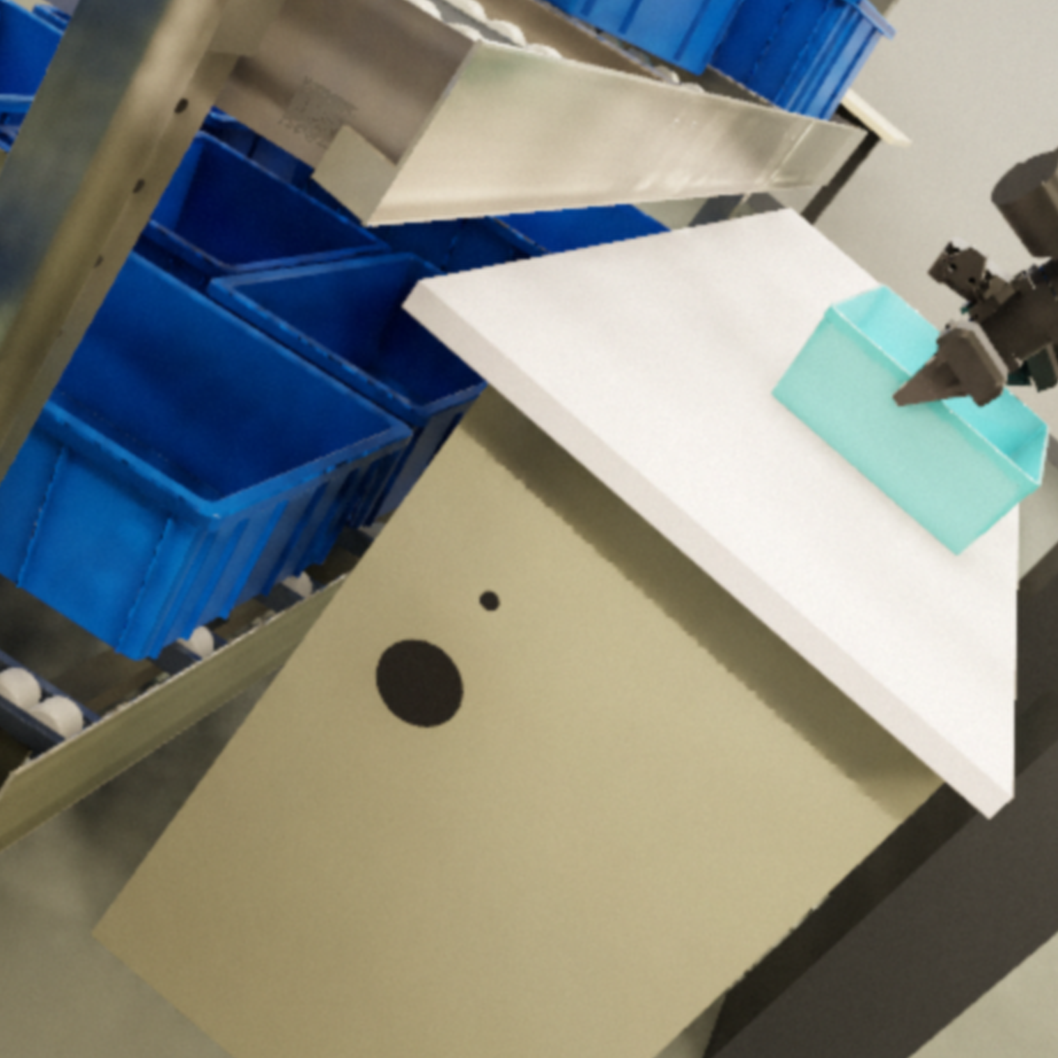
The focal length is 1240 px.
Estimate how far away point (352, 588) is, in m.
0.89
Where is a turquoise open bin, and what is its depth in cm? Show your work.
Position in the image: (955, 453)
Edge pixels: (814, 327), (1018, 504)
Span in pixels = sqrt((1018 - 814)^2 + (504 - 327)^2) = 270 px
True span ≈ 22.6 cm
Depth = focal length * true span / span in pixels = 1240 * 22.6 / 270 = 103.8 cm
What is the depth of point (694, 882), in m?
0.88
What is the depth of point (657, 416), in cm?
85.7
